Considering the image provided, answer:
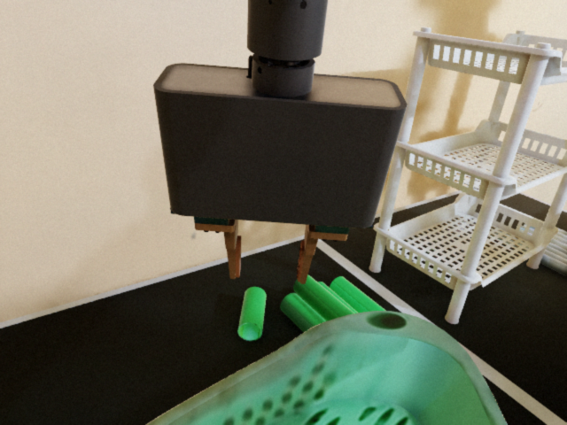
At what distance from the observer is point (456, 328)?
0.590 m

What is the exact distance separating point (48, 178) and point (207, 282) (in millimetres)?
255

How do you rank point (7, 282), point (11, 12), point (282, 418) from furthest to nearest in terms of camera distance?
point (7, 282) > point (11, 12) > point (282, 418)

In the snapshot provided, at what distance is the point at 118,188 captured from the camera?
0.572 meters

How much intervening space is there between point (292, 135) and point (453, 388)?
0.212m

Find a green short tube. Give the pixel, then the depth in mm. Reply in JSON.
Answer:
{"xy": [254, 317], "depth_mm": 534}

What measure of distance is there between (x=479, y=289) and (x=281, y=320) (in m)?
0.330

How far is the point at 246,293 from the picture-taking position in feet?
1.908

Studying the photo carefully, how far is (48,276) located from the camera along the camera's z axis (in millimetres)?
570

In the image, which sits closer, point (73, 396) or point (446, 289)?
point (73, 396)

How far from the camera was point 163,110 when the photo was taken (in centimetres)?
24.0

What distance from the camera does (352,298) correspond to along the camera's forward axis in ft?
1.934

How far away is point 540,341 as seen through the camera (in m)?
0.580

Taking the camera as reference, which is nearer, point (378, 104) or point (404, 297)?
point (378, 104)

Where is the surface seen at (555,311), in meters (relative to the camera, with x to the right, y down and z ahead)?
(0.406, 0.148, 0.641)

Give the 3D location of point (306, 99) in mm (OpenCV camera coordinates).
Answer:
(13, -63, 238)

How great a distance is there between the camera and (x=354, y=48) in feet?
2.272

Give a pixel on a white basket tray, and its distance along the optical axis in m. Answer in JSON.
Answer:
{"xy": [466, 54], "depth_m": 0.622}

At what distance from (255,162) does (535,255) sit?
2.167 ft
